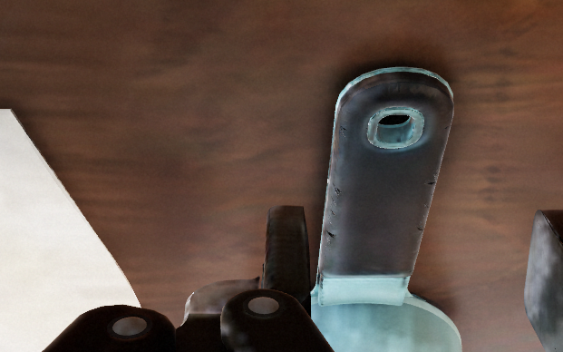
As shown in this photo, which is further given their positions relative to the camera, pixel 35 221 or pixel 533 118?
pixel 35 221

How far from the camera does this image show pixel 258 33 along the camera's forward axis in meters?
0.160

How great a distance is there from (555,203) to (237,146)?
0.076 meters

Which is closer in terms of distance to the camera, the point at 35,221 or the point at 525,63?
the point at 525,63

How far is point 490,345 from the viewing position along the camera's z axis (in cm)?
26.7

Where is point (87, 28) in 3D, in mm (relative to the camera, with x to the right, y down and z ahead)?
(-35, -26, 158)

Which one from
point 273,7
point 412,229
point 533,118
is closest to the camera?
point 273,7

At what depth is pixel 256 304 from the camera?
12.1 centimetres

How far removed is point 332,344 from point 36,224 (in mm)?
80

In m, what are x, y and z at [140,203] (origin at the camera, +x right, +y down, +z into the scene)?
(-0.033, 0.006, 0.204)

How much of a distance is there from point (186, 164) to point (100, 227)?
0.111ft

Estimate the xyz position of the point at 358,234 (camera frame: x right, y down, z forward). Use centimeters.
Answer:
(1.8, 1.3, 20.2)

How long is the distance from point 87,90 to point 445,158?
0.077 m

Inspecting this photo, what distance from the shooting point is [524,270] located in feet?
0.756

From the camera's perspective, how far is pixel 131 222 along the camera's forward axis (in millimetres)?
210

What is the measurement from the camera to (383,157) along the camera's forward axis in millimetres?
178

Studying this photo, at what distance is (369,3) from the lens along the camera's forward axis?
0.154 metres

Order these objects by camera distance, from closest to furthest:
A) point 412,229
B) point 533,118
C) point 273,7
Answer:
point 273,7
point 533,118
point 412,229

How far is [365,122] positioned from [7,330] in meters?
0.139

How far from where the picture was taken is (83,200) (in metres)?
0.203

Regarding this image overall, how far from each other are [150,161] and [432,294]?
0.093m

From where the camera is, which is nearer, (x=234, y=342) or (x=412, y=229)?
(x=234, y=342)

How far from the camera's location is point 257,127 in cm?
18.2
